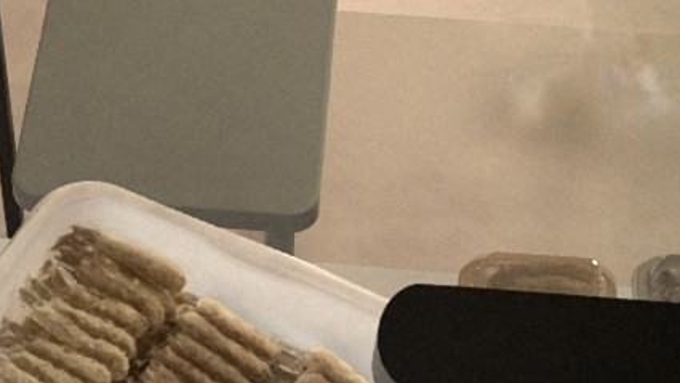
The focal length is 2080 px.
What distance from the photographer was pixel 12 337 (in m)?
1.461

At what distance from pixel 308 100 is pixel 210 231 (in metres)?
0.668

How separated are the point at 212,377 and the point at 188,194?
0.597 metres

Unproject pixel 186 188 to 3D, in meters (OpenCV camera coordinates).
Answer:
(-0.153, -0.003, 2.068)

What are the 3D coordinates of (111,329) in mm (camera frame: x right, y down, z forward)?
(-162, 98, 1473)

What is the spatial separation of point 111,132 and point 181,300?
0.610 metres

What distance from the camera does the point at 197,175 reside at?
2.079 metres

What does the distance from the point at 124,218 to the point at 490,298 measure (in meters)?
0.970

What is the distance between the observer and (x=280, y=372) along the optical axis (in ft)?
4.953

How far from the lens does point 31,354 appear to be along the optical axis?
4.786 feet

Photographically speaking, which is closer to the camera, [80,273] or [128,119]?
[80,273]

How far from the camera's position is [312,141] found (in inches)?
83.19

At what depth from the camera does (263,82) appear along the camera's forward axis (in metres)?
2.161

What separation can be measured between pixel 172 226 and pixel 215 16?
2.451ft

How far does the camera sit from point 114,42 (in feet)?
7.176

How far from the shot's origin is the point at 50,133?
82.85 inches

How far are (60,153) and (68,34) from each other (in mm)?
163

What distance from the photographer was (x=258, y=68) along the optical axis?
2173 mm

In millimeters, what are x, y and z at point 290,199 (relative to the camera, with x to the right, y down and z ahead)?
(-49, 8, 2065)
